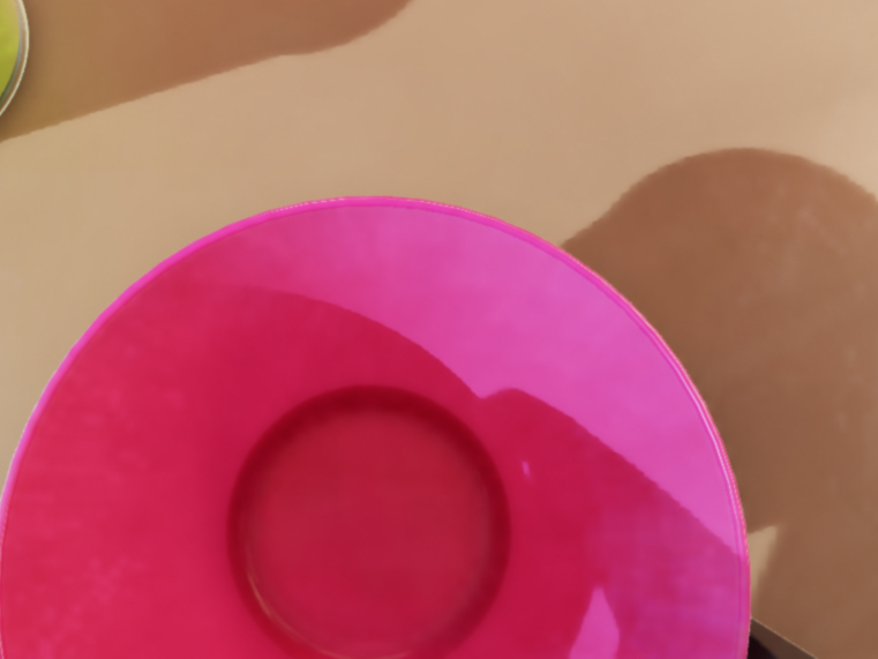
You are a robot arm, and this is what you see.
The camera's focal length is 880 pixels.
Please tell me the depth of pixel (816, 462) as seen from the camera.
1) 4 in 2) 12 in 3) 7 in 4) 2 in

3) 7 in

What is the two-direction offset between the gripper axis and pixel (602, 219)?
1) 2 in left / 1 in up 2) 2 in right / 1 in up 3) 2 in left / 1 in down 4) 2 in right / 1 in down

2) 2 in right / 1 in up

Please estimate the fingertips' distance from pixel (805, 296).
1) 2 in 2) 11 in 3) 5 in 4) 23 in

3) 5 in

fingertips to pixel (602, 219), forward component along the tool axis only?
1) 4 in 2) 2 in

1) 4 in

